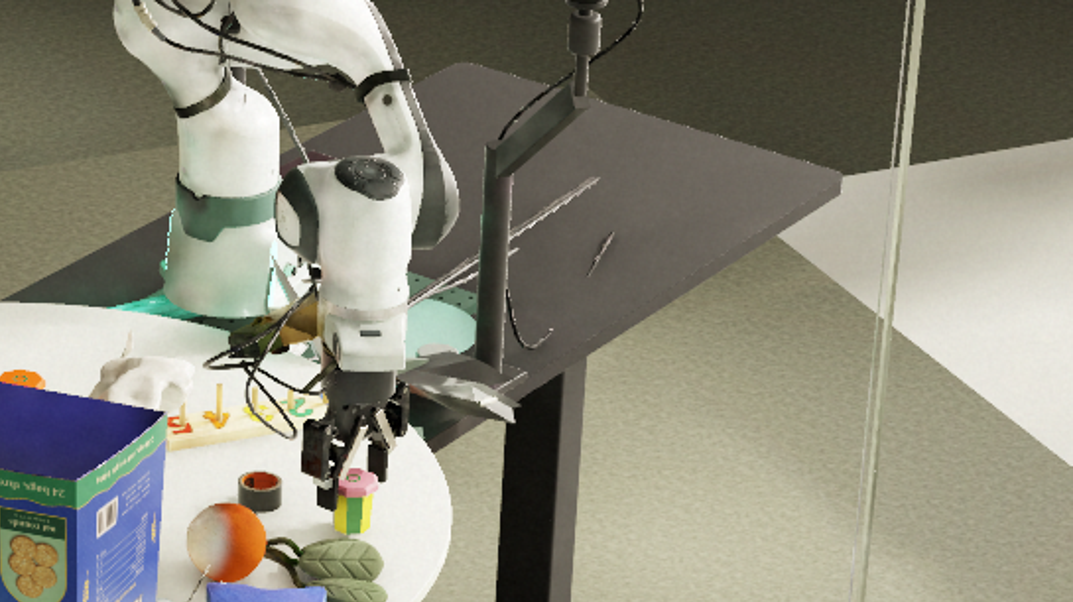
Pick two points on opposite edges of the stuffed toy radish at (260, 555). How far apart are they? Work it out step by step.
Actual size: about 18.9 cm
Opposite edges: (191, 557), (379, 554)
Size in the image = sqrt((379 - 191)^2 + (557 - 554)^2) = 188 px
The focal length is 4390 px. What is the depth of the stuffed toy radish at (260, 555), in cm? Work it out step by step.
Depth = focal length * actual size / size in the image = 4390 * 18.9 / 188 = 441.3 cm
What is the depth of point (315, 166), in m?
4.332
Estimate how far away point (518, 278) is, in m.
5.212
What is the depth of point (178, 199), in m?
4.889
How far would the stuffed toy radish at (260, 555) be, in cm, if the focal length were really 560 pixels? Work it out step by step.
Depth = focal length * actual size / size in the image = 560 * 18.9 / 188 = 56.3 cm
